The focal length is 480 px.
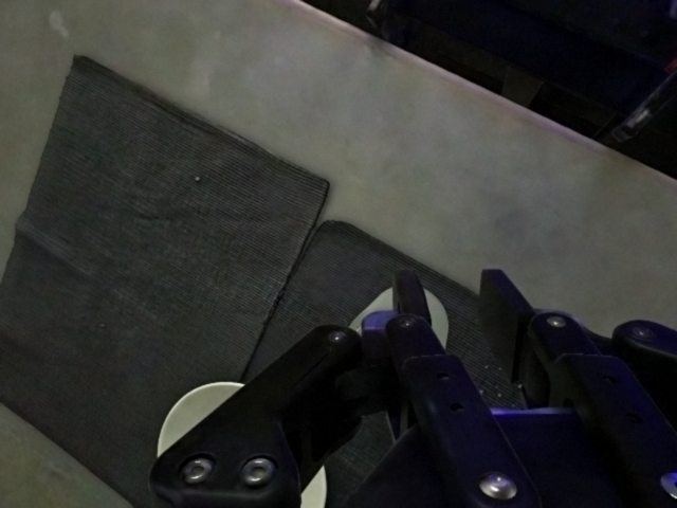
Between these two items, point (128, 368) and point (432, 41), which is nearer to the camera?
point (128, 368)

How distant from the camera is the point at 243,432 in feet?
0.281

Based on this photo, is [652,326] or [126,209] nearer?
[652,326]

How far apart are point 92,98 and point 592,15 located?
50.5 centimetres

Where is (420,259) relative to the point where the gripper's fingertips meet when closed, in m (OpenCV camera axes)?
(0.040, -0.008, 0.288)

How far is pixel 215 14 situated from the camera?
48.3 centimetres

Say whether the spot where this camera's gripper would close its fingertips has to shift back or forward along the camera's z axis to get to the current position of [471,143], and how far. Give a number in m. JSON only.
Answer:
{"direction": "forward", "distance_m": 0.264}

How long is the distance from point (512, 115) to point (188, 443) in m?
0.411

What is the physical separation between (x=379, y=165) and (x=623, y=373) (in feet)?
1.247

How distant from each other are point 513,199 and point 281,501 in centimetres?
40.0

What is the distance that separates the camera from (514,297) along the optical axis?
139 mm

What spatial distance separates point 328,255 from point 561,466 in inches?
15.85

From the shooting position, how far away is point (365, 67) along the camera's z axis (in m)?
0.449

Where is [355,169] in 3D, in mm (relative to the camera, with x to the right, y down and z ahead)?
(17, -81, 463)

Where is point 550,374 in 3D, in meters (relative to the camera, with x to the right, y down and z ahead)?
(0.046, 0.026, 0.105)

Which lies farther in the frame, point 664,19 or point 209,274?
point 209,274

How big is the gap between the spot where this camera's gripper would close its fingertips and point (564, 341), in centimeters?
5.8

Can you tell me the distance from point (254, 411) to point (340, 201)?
1.274 feet

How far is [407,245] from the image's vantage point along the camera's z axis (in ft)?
1.501

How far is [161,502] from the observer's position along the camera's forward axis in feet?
0.247

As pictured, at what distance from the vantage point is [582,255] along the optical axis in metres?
0.417

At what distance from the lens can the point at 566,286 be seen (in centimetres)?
42.4

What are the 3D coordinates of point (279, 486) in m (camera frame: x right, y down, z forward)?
(-0.009, 0.036, 0.075)

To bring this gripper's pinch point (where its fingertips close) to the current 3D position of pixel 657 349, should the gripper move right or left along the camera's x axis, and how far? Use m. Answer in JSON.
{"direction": "right", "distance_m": 0.035}

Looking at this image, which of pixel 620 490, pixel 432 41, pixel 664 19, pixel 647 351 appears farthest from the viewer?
pixel 432 41

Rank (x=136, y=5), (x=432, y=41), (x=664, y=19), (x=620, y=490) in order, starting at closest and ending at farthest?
(x=620, y=490)
(x=664, y=19)
(x=136, y=5)
(x=432, y=41)

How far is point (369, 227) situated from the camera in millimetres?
465
